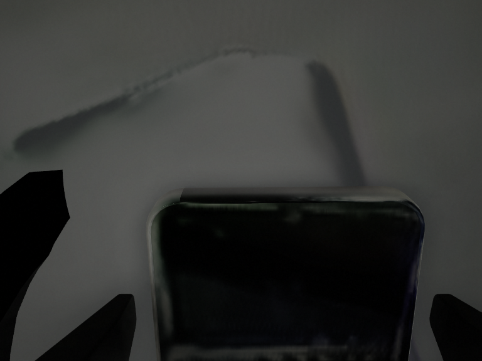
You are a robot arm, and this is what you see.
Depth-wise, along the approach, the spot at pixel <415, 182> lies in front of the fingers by 1.7 cm.
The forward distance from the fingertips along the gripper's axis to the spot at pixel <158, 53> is 2.0 cm.
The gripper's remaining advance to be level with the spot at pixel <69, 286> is 1.4 cm.
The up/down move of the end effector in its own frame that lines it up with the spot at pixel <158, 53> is 7.0 cm up.
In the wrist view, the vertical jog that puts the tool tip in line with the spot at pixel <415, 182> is 3.3 cm up.
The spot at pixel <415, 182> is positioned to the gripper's right.
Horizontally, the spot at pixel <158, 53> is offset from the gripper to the left.
